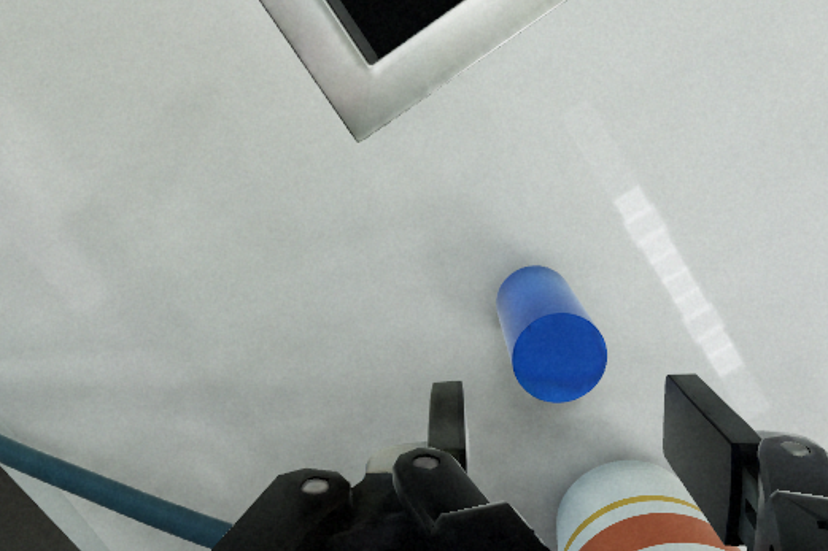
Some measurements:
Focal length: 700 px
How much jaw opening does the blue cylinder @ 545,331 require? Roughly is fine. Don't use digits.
three centimetres
